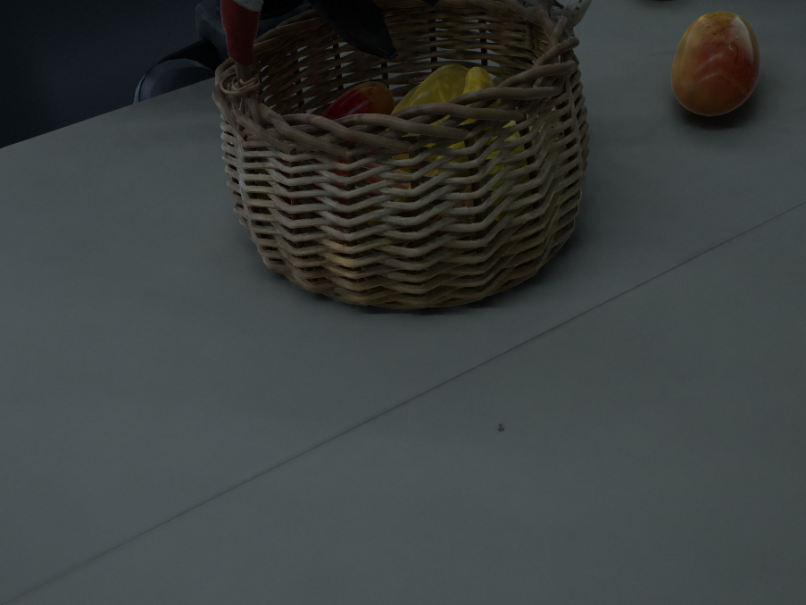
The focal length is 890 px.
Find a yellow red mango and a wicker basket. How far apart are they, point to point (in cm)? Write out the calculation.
Yellow red mango: at (709, 57), depth ≈ 57.7 cm
Wicker basket: at (541, 28), depth ≈ 51.5 cm
Difference across the image ≈ 12.2 cm
Depth difference = 57.7 − 51.5 = 6.2 cm
Straight-line distance = √(difference across the image² + depth difference²) = √(12.2² + 6.2²) = 13.7 cm
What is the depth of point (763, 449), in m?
0.388
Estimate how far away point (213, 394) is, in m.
0.451
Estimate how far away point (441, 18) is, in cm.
56.9
